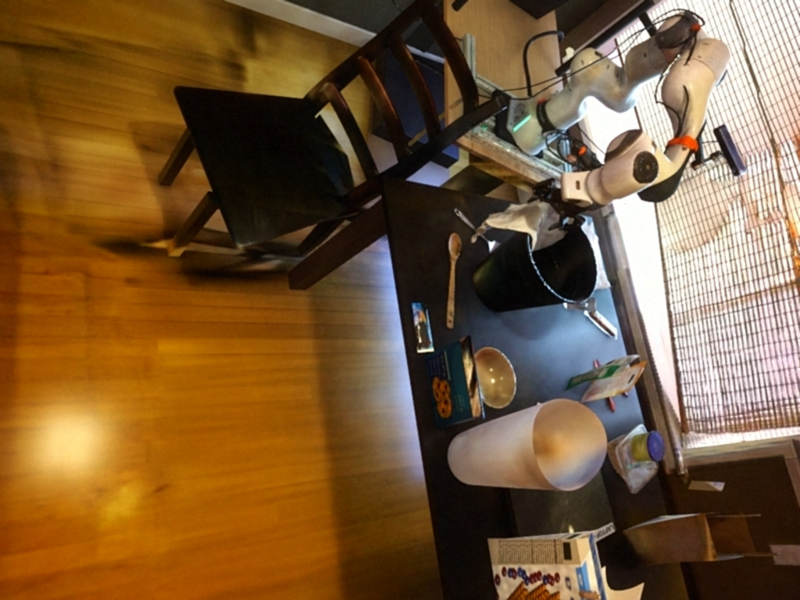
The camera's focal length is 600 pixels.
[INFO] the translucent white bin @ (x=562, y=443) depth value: 4.8 feet
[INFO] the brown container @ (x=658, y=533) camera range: 5.7 feet
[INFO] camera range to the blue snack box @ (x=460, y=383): 4.8 feet
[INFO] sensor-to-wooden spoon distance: 5.8 feet
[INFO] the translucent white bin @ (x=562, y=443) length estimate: 1.2 feet
